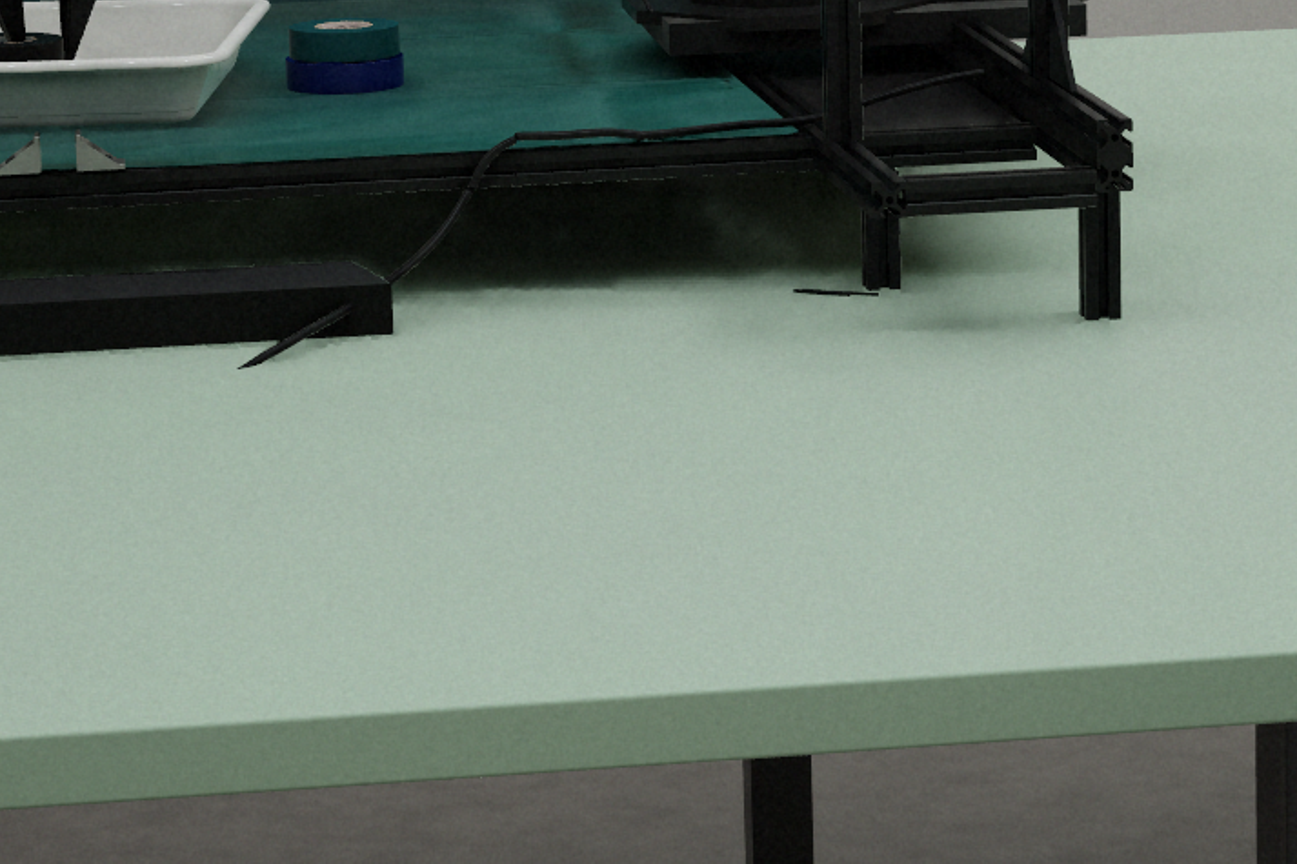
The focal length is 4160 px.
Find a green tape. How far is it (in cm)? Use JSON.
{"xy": [361, 31], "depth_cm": 261.4}
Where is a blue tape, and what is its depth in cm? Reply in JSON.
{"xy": [339, 75], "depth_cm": 261.2}
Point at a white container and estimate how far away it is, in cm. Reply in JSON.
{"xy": [180, 59], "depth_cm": 248.5}
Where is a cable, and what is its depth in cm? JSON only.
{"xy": [553, 135], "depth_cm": 239.0}
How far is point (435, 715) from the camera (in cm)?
163.1
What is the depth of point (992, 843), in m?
3.679
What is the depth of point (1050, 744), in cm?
395.1
